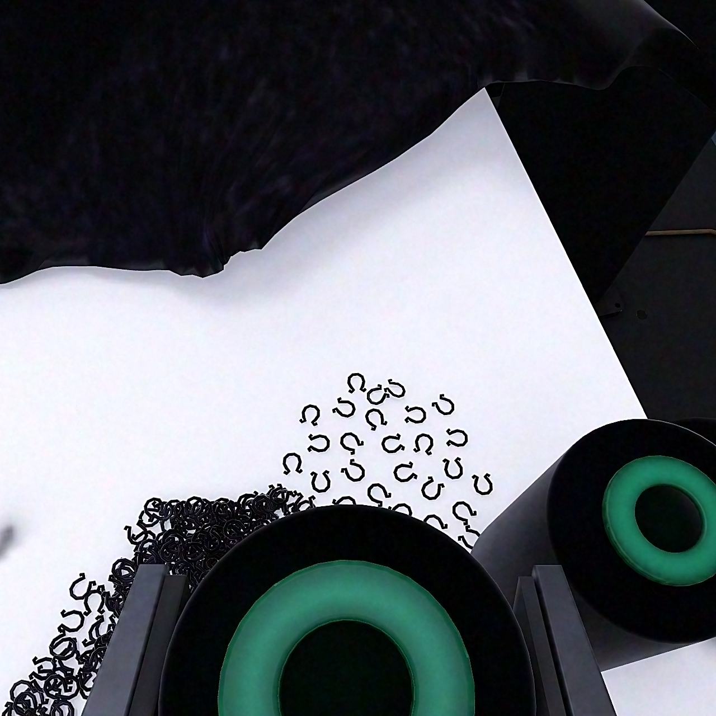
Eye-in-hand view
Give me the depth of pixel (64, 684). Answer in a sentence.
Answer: I'd estimate 24.8 cm.
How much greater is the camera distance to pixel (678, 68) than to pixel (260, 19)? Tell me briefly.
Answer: 4.6 cm, approximately.
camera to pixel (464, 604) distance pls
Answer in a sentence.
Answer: It's about 9.3 cm away.
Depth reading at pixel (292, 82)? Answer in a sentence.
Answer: That's 29.6 cm.
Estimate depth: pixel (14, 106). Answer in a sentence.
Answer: I'd estimate 29.3 cm.
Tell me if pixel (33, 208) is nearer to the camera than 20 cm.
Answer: nope
